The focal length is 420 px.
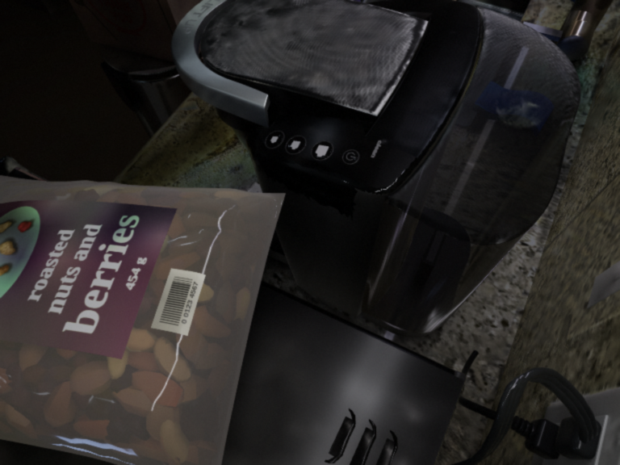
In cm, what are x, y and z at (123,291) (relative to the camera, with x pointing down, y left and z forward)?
(2.5, 8.0, 18.3)

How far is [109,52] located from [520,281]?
43.03 inches

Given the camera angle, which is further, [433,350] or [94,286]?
[433,350]

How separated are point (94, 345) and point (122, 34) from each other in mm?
1092

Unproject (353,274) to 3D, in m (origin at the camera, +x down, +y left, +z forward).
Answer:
(0.039, -0.040, 0.388)

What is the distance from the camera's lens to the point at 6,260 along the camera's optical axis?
202 mm

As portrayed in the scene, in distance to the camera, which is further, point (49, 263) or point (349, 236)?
point (349, 236)

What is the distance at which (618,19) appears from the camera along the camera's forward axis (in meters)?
0.755

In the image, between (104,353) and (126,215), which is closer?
(104,353)

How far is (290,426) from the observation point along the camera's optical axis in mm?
206

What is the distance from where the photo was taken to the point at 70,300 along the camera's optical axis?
7.24 inches

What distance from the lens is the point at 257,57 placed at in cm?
29.9

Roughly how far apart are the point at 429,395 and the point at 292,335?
7.5 cm

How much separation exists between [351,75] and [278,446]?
0.225 metres

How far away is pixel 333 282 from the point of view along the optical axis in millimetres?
442

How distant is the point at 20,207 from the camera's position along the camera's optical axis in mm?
223

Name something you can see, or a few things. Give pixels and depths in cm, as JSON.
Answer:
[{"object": "black countertop appliance", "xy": [521, 161], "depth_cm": 26.2}]

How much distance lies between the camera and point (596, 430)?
240 millimetres
